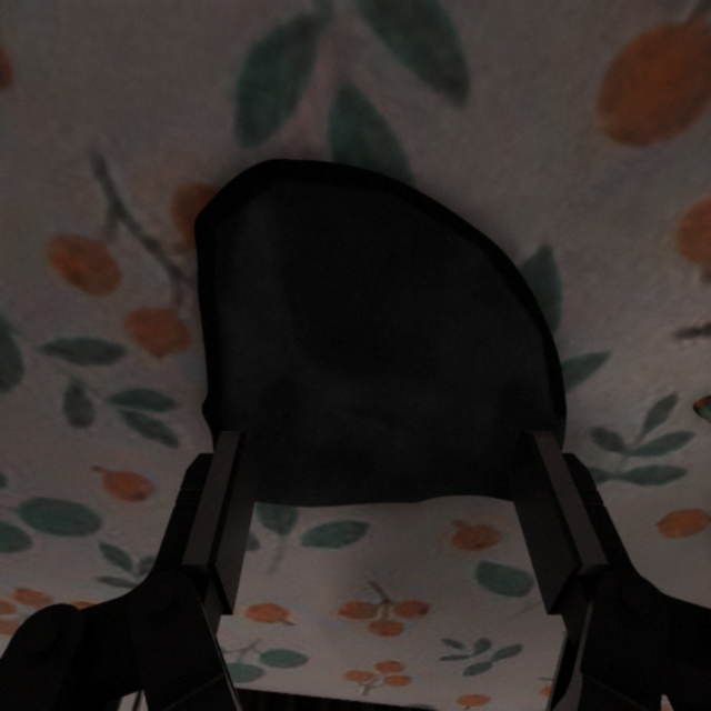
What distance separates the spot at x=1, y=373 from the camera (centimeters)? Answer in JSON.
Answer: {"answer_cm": 17.4}
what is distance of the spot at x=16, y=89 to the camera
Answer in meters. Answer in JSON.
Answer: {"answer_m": 0.119}
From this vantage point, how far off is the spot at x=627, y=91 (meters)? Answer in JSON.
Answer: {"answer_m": 0.120}
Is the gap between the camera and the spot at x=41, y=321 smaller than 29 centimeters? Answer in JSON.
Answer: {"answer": true}
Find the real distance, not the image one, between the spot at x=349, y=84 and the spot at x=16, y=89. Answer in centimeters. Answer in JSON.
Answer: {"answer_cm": 8.1}
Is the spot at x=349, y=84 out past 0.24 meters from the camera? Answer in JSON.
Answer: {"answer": false}
